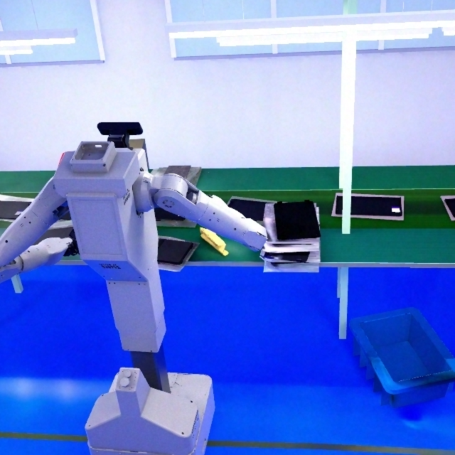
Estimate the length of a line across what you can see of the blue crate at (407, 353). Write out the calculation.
Real span ~ 47.5 cm
Edges: (359, 365), (447, 348)
Apparent span = sqrt((447 - 359)**2 + (365 - 348)**2) = 90 px
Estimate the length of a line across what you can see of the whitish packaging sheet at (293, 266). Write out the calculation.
Real span ~ 26.4 cm
Edges: (263, 266), (319, 266)
Apparent span = 319 - 263 = 56 px
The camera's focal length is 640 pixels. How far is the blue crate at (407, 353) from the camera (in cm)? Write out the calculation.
Distance from the camera = focal length * real span / apparent span = 640 * 47.5 / 90 = 337.8 cm
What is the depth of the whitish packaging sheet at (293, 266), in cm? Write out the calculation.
Distance from the camera = focal length * real span / apparent span = 640 * 26.4 / 56 = 301.7 cm
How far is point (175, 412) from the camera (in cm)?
278.8
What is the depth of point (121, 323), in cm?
272.9
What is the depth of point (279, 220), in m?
3.14
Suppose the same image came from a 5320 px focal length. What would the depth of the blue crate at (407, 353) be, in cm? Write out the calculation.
Distance from the camera = focal length * real span / apparent span = 5320 * 47.5 / 90 = 2807.8 cm
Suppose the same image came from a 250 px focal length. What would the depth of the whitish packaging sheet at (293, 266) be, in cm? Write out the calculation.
Distance from the camera = focal length * real span / apparent span = 250 * 26.4 / 56 = 117.9 cm
